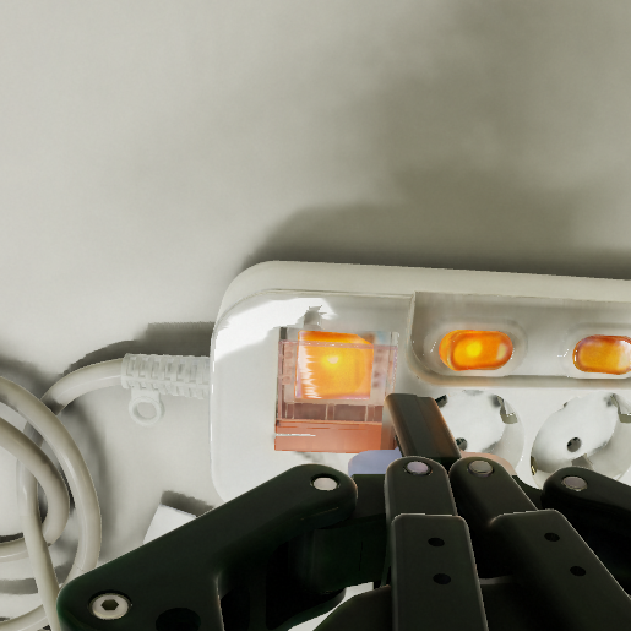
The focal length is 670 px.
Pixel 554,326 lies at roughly 0.188 meters from the camera.
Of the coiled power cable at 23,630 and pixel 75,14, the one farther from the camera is the coiled power cable at 23,630.
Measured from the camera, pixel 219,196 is 0.205 meters away.
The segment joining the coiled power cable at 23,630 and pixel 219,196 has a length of 0.184 meters.
